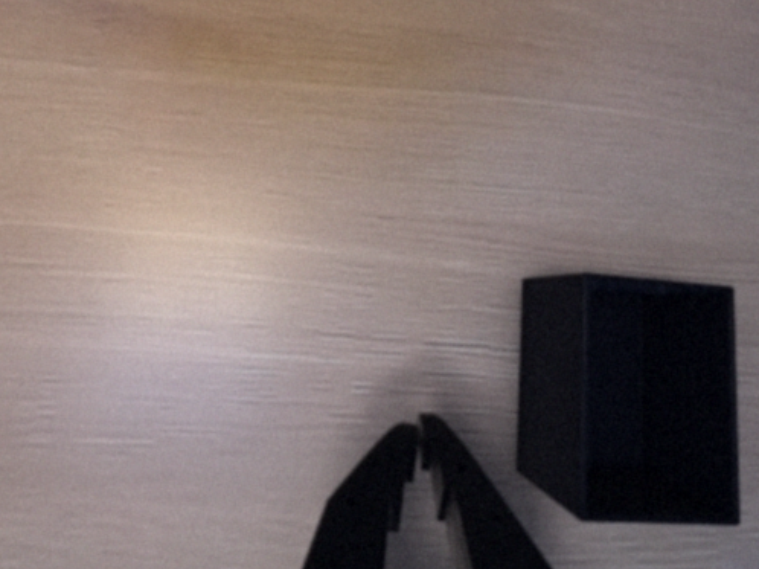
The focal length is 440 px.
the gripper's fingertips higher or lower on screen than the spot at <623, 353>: lower
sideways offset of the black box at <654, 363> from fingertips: right: 11cm
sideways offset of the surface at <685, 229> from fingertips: right: 14cm
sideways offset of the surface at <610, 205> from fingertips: right: 10cm
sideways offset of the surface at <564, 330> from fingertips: right: 7cm
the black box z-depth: 16cm
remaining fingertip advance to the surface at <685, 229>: 9cm
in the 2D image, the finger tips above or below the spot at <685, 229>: below
